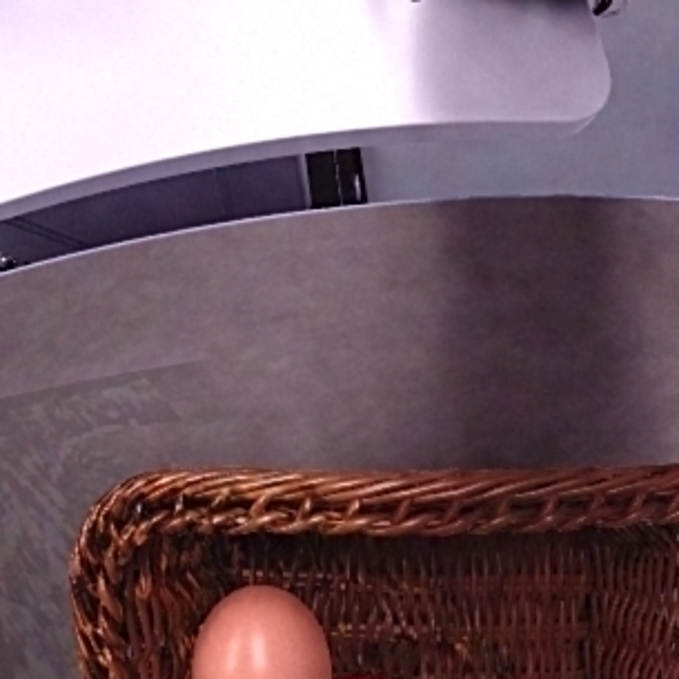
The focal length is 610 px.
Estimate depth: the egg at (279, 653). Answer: 0.151 metres.
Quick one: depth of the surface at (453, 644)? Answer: 0.193 metres.
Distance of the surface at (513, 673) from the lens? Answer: 0.190 metres.
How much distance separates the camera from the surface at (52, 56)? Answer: 0.217 metres.
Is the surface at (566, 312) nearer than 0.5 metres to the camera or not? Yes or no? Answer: Yes.
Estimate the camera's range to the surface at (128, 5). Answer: 0.219 metres.
